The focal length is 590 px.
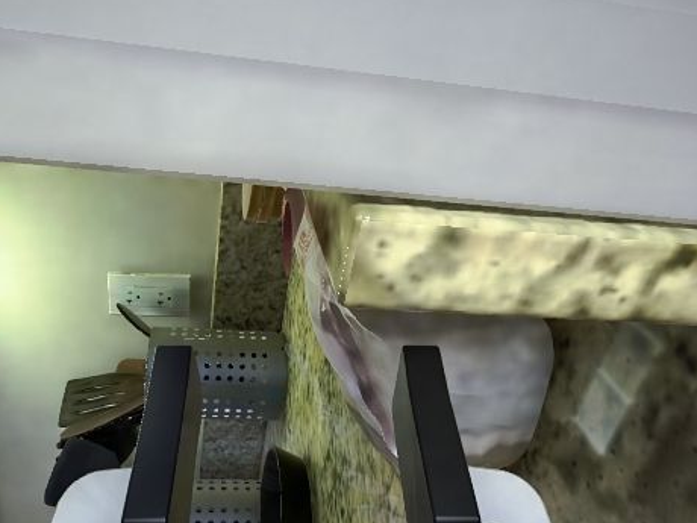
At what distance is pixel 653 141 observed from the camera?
0.105 metres

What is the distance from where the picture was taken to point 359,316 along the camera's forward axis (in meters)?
0.176

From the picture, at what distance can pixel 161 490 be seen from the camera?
0.088m

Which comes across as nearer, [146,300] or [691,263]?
[691,263]

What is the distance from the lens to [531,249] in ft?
0.363

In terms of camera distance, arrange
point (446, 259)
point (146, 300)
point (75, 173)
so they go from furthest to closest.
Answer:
point (146, 300) → point (75, 173) → point (446, 259)

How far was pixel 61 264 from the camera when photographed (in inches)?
29.58

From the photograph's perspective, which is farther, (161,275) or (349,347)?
(161,275)

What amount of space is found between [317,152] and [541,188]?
0.041 m

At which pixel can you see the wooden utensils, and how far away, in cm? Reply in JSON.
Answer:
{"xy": [135, 405], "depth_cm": 73.6}

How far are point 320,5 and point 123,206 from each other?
71.0cm

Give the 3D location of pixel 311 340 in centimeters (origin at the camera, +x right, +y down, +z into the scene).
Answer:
(-4.2, 8.5, 63.0)

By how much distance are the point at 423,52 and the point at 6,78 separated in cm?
6.0

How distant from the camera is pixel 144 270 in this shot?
780 mm

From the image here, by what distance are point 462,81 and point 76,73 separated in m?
0.057

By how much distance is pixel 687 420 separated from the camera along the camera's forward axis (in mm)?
160

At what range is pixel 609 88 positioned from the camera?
9.7 cm

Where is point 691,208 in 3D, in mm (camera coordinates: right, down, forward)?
(63, -10, 117)
